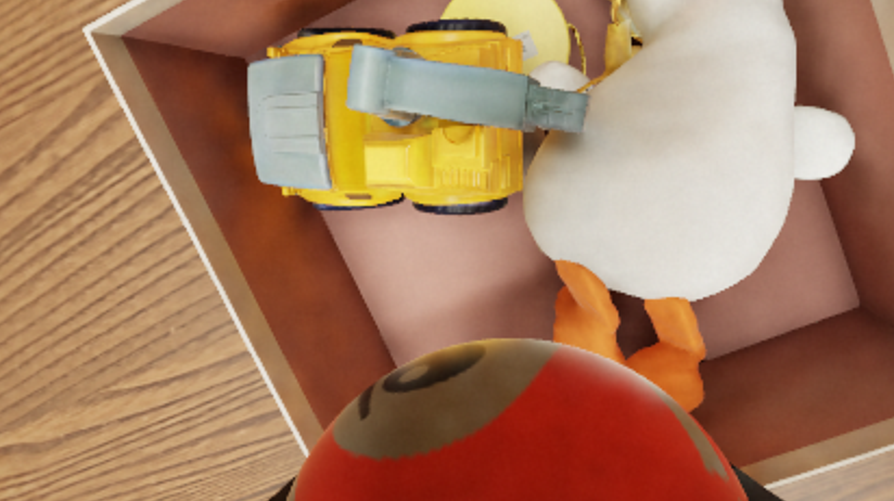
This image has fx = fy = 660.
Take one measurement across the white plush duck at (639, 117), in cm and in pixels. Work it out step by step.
Physical size ≈ 8.5 cm
Opposite edges: (546, 60), (787, 207)
Size in pixels = √((787 - 546)² + (207 - 60)²) = 282 px
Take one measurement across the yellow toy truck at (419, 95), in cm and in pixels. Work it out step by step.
Physical size ≈ 6.2 cm
Opposite edges: (419, 21), (419, 212)
Size in pixels = 212 - 21 = 191 px
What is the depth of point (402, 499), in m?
0.061
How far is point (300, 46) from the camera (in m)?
0.221
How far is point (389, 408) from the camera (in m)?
0.070
